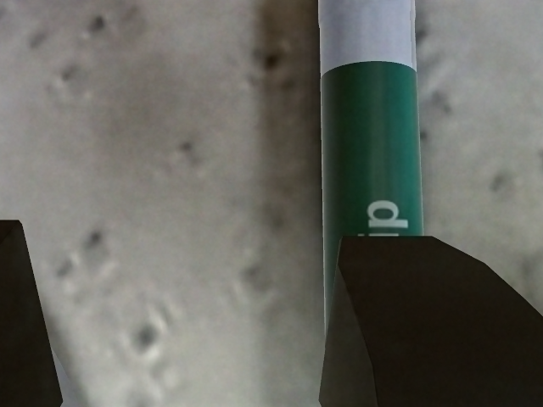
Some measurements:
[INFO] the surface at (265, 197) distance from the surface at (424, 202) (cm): 3.0
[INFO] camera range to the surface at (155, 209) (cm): 12.2
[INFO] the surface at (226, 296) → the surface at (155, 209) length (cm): 2.2
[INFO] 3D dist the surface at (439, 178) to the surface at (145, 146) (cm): 5.7
